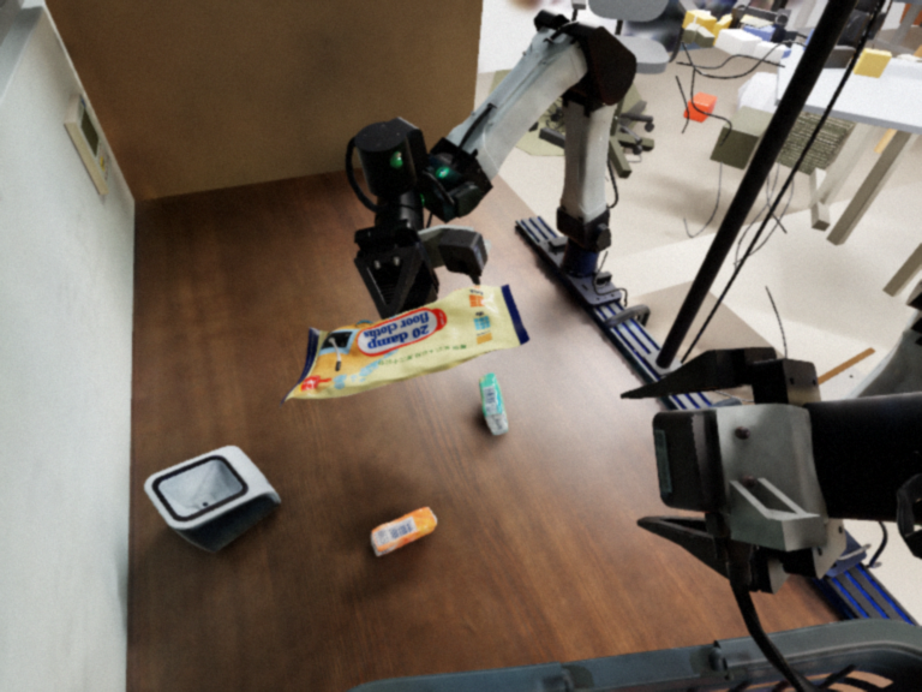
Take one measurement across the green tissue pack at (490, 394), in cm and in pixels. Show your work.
Physical span ≈ 8.8 cm
Endpoints: (486, 373), (498, 434)
Span in the image = √((498 - 486)² + (434 - 373)²) = 62 px
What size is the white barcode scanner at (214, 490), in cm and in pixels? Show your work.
Physical span ≈ 11.7 cm
Endpoints: (169, 524), (253, 462)
Span in the image = √((253 - 169)² + (524 - 462)²) = 104 px
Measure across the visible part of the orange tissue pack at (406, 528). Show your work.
Physical span ≈ 7.7 cm
Endpoints: (372, 544), (434, 516)
Span in the image = √((434 - 372)² + (544 - 516)²) = 68 px
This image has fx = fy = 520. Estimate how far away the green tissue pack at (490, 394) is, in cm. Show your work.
Distance = focal length · physical span / span in the image = 520 · 8.8 / 62 = 73.8 cm
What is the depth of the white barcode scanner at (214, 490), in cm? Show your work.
Distance = focal length · physical span / span in the image = 520 · 11.7 / 104 = 58.5 cm
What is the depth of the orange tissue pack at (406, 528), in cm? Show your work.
Distance = focal length · physical span / span in the image = 520 · 7.7 / 68 = 58.9 cm
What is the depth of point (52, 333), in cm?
56.0
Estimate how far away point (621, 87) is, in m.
0.67
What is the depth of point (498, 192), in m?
1.21
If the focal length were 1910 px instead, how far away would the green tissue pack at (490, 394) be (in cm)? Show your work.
Distance = focal length · physical span / span in the image = 1910 · 8.8 / 62 = 271.1 cm
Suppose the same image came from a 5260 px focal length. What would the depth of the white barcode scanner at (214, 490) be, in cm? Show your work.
Distance = focal length · physical span / span in the image = 5260 · 11.7 / 104 = 591.7 cm
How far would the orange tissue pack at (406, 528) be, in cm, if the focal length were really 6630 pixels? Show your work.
Distance = focal length · physical span / span in the image = 6630 · 7.7 / 68 = 750.8 cm
